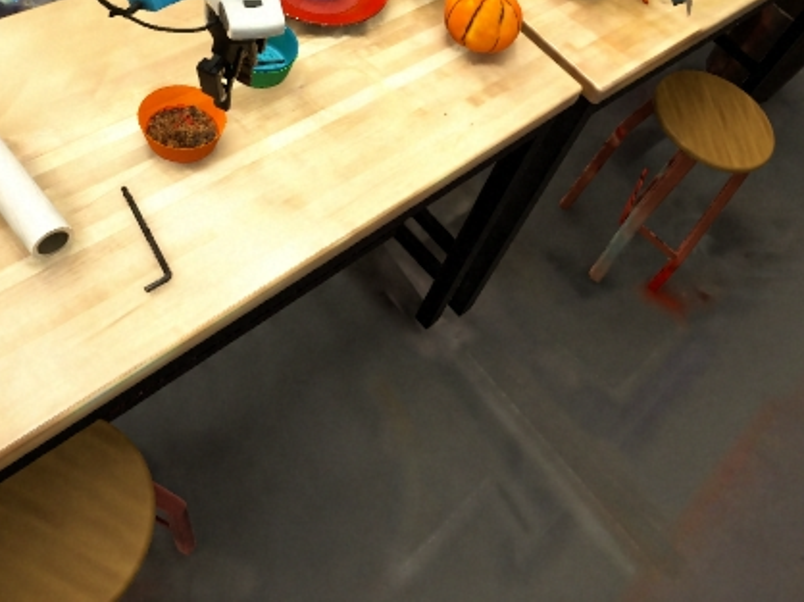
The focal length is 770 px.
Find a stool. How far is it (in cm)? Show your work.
Location: (737, 124)
Endpoints: (605, 247), (739, 88)
Size in pixels = sqrt((739 - 605)^2 + (247 - 88)^2) = 208 px
True size: about 58.1 cm
Distance from the camera = focal length * true size / size in pixels = 770 * 58.1 / 208 = 215.1 cm
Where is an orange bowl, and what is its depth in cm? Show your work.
Location: (179, 154)
Endpoints: (151, 92), (211, 152)
Size in pixels = sqrt((211 - 151)^2 + (152 - 92)^2) = 85 px
True size: about 12.4 cm
Distance from the camera = focal length * true size / size in pixels = 770 * 12.4 / 85 = 112.3 cm
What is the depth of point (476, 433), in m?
2.01
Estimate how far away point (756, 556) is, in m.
2.02
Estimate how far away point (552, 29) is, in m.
1.48
